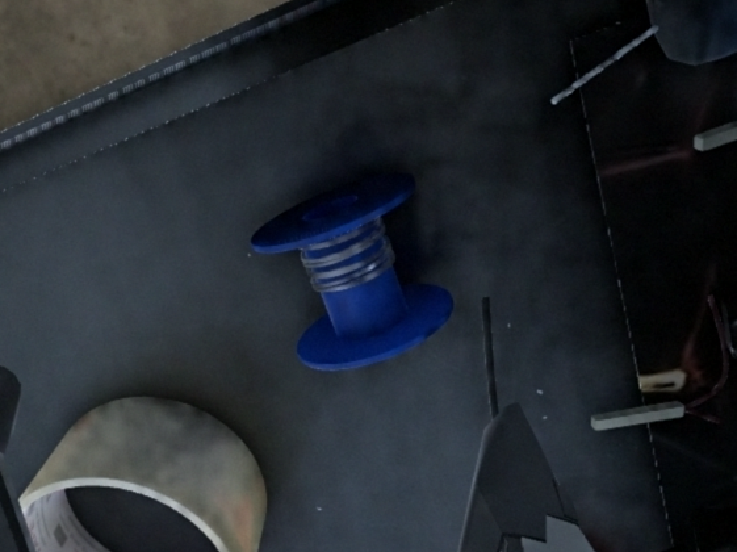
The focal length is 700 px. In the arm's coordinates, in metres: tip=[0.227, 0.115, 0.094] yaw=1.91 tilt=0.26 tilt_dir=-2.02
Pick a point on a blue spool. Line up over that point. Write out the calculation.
Blue spool: pixel (348, 217)
Spot straight below the gripper: (312, 255)
Error right in the image ≈ 0.014 m
Error up in the image ≈ 0.024 m
Image right, in the arm's axes = (cos(yaw), sin(yaw)) = (cos(1.91), sin(1.91)) = (-0.333, 0.943)
Image up, in the arm's axes = (-sin(yaw), cos(yaw)) = (-0.943, -0.333)
Move = error right · image right + error up · image up = 0.014 · (-0.333, 0.943) + 0.024 · (-0.943, -0.333) = (-0.027, 0.005) m
Goal = tip + move = (0.227, 0.115) + (-0.027, 0.005) = (0.200, 0.120) m
Length of the move = √((-0.027)² + 0.005²) = 0.027 m
Lined up before moving (within 0.02 m)? 0.027 ≥ 0.02, so no
